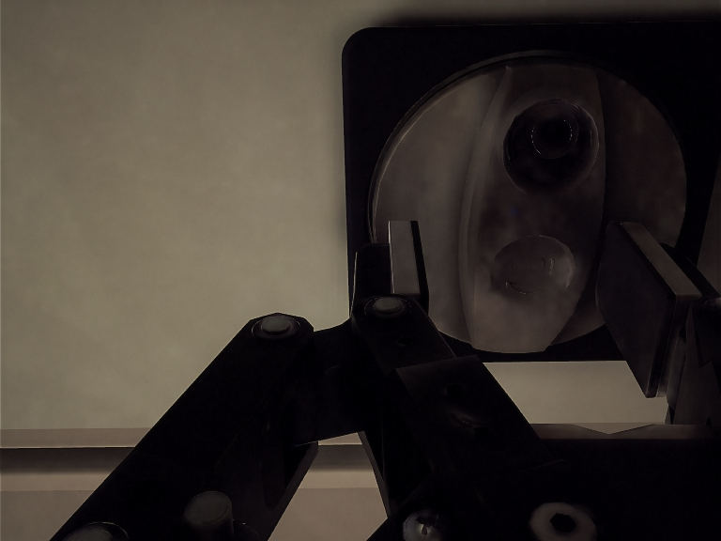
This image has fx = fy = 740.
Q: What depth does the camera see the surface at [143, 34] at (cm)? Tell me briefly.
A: Along the camera's viewing axis, the surface at [143, 34] is 16 cm out.
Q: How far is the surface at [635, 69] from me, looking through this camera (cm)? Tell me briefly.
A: Measured from the camera, the surface at [635, 69] is 16 cm away.
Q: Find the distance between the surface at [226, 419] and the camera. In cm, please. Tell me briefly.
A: Measured from the camera, the surface at [226, 419] is 10 cm away.
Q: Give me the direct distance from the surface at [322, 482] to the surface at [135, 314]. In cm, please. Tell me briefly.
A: distance from the surface at [322, 482] to the surface at [135, 314] is roughly 8 cm
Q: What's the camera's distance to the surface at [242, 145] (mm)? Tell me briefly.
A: Looking through the camera, the surface at [242, 145] is about 175 mm away.
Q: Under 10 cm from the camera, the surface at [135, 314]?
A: No
